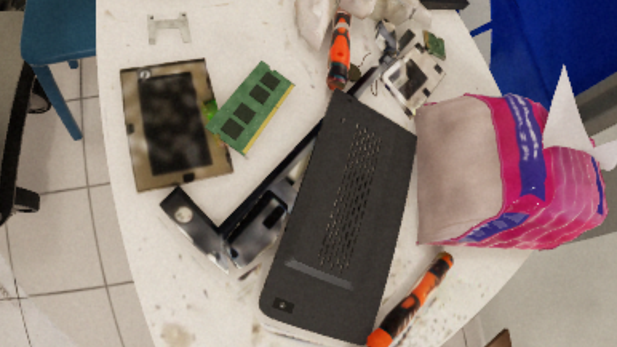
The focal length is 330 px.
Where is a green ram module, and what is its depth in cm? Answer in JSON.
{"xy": [250, 109], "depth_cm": 20.6}
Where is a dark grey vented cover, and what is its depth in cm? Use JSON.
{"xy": [336, 298], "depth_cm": 17.3}
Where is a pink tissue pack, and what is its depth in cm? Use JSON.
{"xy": [536, 199], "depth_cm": 15.6}
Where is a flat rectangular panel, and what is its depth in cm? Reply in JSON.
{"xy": [151, 98], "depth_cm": 18.9}
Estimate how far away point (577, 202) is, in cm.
16.8
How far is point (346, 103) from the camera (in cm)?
22.4
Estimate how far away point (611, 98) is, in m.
0.220
